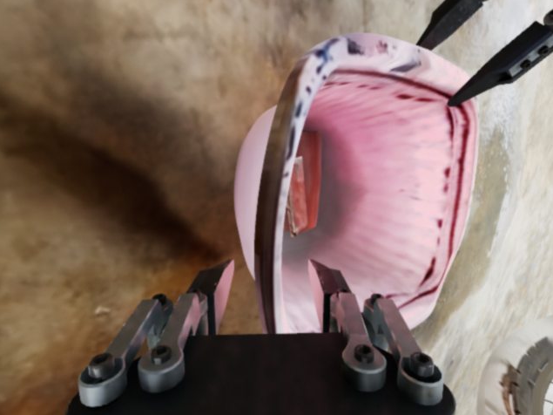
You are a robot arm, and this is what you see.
Question: Does the surface at [97, 413] appear deeper in the image than the surface at [214, 343]?
A: No
B: Yes
Answer: A

Question: Please tell me the depth of the surface at [439, 26] as seen from the camera.
A: 1.02 m
B: 0.48 m
C: 0.11 m
D: 0.22 m
Answer: D

Question: Tell me which of the surface at [261, 117] and the surface at [390, 281] sits nearer to the lens.
A: the surface at [390, 281]
B: the surface at [261, 117]
Answer: B

Question: I'd like the distance from the camera to the surface at [429, 297].
A: 0.27 m
B: 0.15 m
Answer: A

Question: So how far is the surface at [390, 281] from the surface at [97, 413]?
A: 0.27 m
B: 0.54 m
Answer: A

Question: is the surface at [297, 108] closer than 0.08 m to the camera
A: Yes
B: No
Answer: B

Question: What's the as-the-crow-flies distance from the surface at [429, 297] to the surface at [439, 26]?
A: 0.33 m
B: 0.49 m
C: 0.15 m
D: 0.22 m
Answer: D

Question: So how far is the surface at [297, 108] from the surface at [261, 117]?
A: 0.08 m
B: 0.04 m
C: 0.02 m
Answer: A

